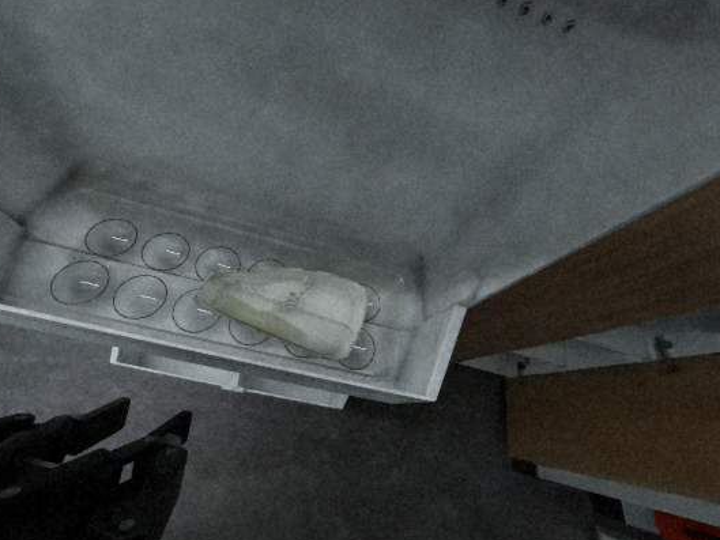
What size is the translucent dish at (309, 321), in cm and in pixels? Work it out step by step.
Physical size ≈ 14.6 cm
Edge pixels: (216, 271), (360, 329)
Size in pixels = √((360 − 216)² + (329 − 271)²) = 155 px
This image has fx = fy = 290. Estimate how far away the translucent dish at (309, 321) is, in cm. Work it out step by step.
Depth = focal length × physical size / size in pixels = 290 × 14.6 / 155 = 27.3 cm
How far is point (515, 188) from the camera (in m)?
0.231
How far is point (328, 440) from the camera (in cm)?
130.5
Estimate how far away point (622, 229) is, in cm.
49.0
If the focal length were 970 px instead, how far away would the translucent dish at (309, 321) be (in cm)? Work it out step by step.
Depth = focal length × physical size / size in pixels = 970 × 14.6 / 155 = 91.4 cm
